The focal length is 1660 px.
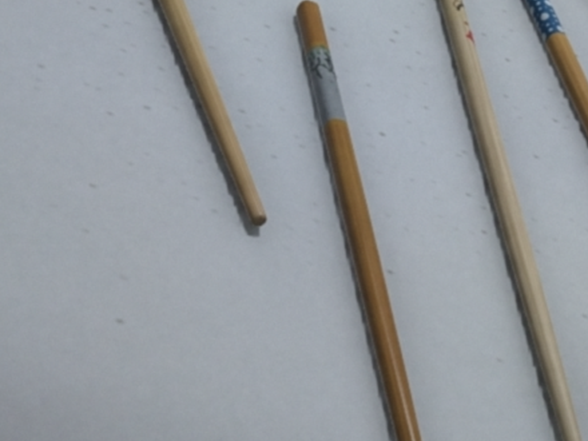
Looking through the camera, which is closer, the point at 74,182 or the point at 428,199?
the point at 74,182

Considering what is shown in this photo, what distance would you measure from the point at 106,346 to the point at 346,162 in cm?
10.8

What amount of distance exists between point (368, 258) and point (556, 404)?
0.200ft

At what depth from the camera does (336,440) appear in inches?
15.19

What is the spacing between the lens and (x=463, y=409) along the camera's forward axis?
41.3cm

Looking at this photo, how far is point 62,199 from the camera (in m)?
0.405

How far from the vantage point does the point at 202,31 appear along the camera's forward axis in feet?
1.584

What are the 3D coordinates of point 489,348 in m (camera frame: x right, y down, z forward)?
(0.051, 0.034, 0.435)

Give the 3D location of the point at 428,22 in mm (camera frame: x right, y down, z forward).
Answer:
(44, -65, 543)

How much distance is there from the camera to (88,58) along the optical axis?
1.476 feet

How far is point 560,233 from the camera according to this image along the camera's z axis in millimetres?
489

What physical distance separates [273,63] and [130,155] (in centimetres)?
7.5

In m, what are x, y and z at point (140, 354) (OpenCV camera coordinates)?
(-0.035, 0.031, 0.378)

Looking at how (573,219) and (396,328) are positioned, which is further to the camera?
(573,219)

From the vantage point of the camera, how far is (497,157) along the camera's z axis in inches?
19.31

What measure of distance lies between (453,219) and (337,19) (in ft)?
0.283

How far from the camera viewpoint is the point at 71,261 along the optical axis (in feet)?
1.281

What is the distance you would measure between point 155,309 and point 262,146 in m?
0.080

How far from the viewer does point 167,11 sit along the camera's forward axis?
475 millimetres

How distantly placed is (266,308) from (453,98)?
0.445ft

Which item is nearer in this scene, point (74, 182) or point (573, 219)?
point (74, 182)
